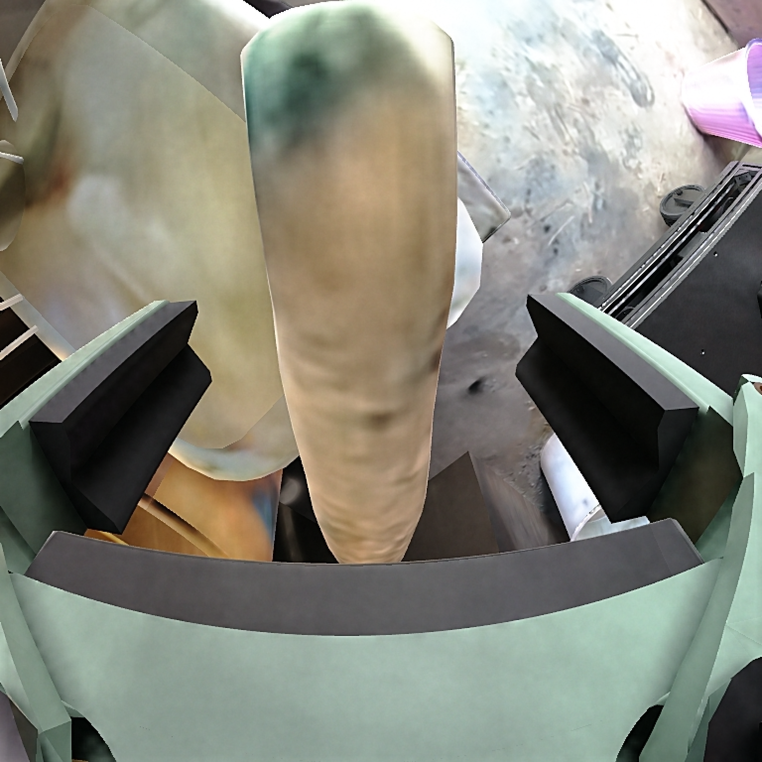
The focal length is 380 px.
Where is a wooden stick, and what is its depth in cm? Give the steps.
Pixel: (359, 340)
Endpoints: (269, 285), (454, 277)
Size in the image = √((454 - 269)² + (285 - 277)²) = 185 px
Actual size ≈ 4.7 cm
Depth = focal length × actual size / size in the image = 380 × 4.7 / 185 = 9.7 cm
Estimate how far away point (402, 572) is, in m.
0.022
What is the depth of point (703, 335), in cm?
52.8
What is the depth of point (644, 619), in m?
0.016
